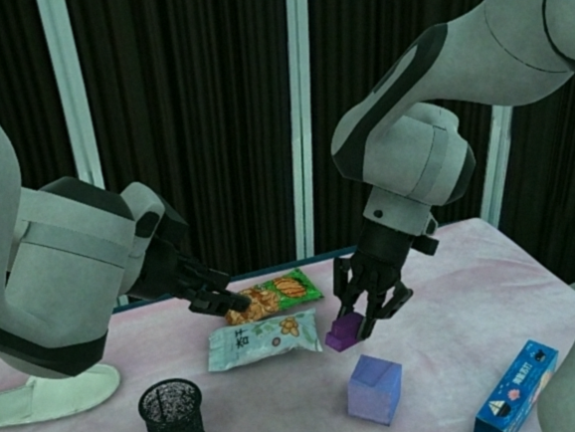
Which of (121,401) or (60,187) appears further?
(121,401)

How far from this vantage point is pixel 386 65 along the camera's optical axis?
1.48m

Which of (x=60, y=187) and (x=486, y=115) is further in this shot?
(x=486, y=115)

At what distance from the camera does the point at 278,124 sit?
158.1cm

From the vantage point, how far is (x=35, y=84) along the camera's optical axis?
1318mm

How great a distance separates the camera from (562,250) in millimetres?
1906

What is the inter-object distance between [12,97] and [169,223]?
80.7 cm

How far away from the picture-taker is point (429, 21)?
56.27 inches

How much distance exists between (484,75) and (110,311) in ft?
1.37

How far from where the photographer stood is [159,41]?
135.2 cm

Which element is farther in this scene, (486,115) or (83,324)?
(486,115)

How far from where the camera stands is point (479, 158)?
5.225 feet

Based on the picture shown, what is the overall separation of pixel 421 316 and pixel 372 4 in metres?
0.69

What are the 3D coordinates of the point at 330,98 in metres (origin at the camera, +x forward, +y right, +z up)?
(1.526, 0.104, 0.281)

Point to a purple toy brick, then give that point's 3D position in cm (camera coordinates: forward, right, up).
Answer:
(343, 338), at (91.2, 8.1, -17.7)

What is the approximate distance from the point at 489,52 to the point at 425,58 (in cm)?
7.2

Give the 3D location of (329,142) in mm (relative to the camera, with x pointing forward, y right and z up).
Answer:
(1585, 105, 181)

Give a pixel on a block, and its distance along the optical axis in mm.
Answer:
(379, 390), 945 mm

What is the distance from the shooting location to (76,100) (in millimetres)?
1318

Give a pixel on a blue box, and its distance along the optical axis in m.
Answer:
(518, 389), 0.952 m
